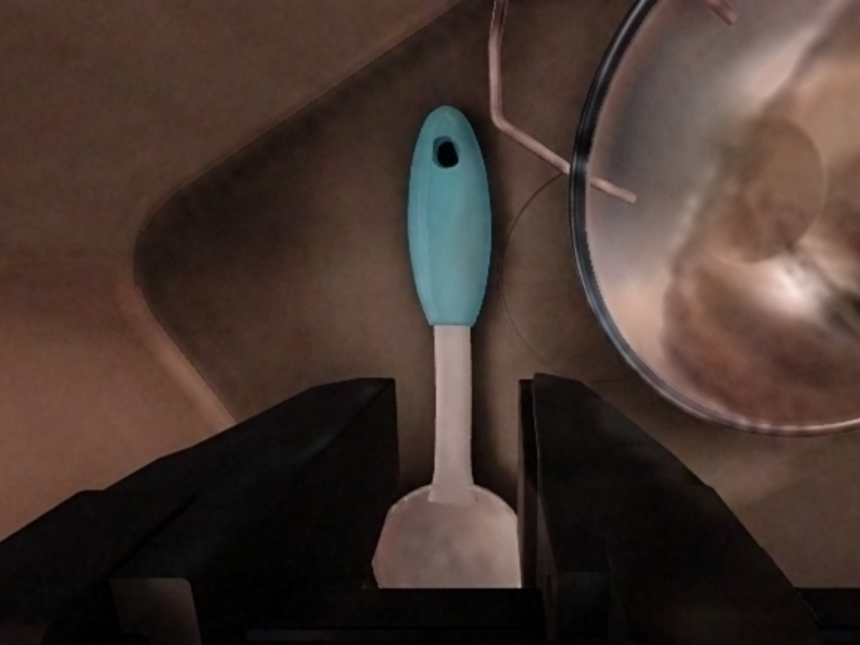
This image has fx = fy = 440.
fingertip-to-point column 715, row 403 lateral offset	right: 2.1 inches
TCP delta to point column 100, row 387	left: 3.0 inches, up: 0.0 inches and forward: 0.7 inches
point column 715, row 403 offset from the fingertips along pointing direction	0.6 inches
